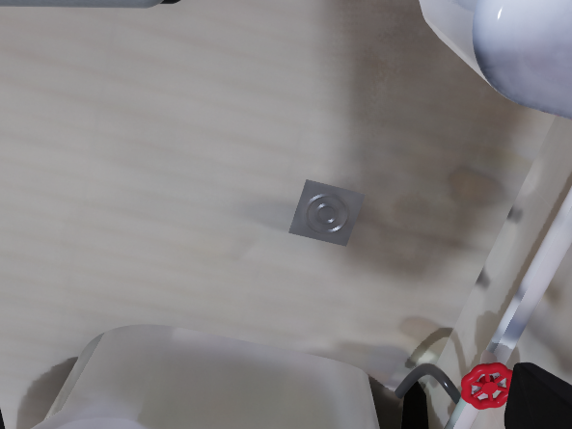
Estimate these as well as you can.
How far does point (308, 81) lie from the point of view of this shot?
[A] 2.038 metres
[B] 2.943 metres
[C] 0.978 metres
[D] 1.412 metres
C
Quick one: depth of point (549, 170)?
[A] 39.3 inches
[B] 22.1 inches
A
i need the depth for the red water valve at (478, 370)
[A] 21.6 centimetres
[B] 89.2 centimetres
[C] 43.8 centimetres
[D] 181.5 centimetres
B
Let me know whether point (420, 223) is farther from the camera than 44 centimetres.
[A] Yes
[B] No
A
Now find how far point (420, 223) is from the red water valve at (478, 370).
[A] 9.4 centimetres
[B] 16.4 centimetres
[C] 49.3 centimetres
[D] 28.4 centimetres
D
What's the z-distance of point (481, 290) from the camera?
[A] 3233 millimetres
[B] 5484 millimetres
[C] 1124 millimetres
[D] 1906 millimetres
C
